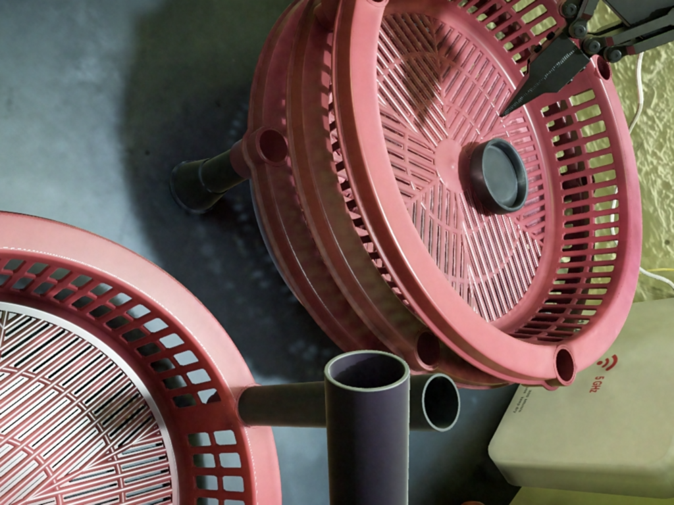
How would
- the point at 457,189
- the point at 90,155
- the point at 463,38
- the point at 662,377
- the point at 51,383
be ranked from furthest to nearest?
the point at 662,377 > the point at 463,38 > the point at 457,189 > the point at 90,155 > the point at 51,383

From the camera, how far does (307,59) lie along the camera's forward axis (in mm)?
376

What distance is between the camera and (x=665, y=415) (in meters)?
0.531

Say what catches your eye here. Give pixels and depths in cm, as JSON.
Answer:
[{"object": "black round cap", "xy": [491, 177], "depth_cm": 49.0}, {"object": "dark tube", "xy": [377, 473], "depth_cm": 18.6}, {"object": "white cable", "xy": [630, 127], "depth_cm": 56.5}, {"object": "pink plastic basket", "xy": [430, 282], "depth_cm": 35.0}]

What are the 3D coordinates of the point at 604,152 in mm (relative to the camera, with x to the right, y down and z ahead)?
(213, -79, 534)

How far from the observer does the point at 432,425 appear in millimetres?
276

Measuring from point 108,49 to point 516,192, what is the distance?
30.7 cm

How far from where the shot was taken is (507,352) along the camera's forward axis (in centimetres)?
38.2

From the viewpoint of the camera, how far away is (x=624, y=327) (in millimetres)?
649

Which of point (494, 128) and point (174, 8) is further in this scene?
point (494, 128)

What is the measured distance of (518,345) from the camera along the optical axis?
389mm

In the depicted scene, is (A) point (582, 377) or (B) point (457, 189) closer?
(B) point (457, 189)

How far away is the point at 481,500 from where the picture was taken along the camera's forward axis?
0.605 metres

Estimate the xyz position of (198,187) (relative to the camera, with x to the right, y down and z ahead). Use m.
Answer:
(-0.092, -0.043, 0.443)

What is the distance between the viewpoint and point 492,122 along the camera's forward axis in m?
0.528

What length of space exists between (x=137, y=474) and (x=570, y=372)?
27.4 cm

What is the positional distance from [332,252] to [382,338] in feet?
0.197

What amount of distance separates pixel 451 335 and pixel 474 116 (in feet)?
0.714
